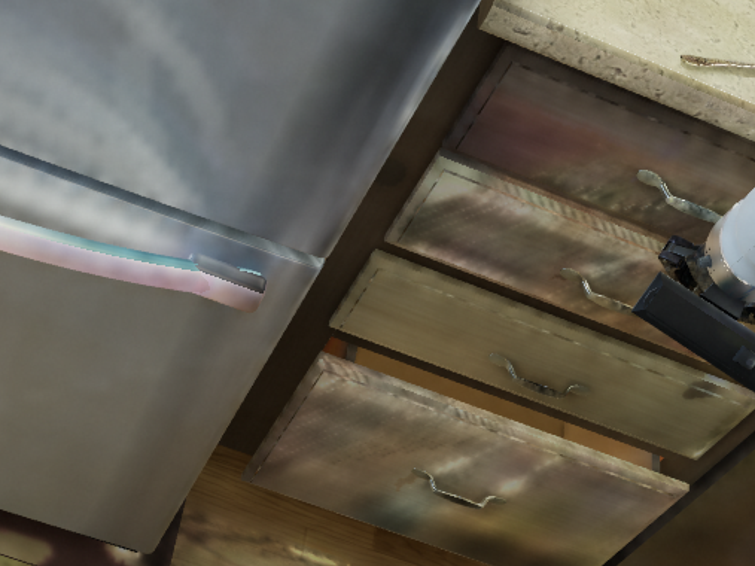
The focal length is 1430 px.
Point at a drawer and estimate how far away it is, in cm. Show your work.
Position in the image: (535, 352)
Opposite edges: (349, 286), (730, 429)
Span in the image = sqrt((730 - 349)^2 + (429 - 286)^2) = 407 px
Actual span: about 48.1 cm
Depth = focal length * actual span / span in the image = 1430 * 48.1 / 407 = 169.0 cm
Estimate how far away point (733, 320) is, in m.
1.275
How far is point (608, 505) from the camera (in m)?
1.772
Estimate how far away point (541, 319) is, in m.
1.590
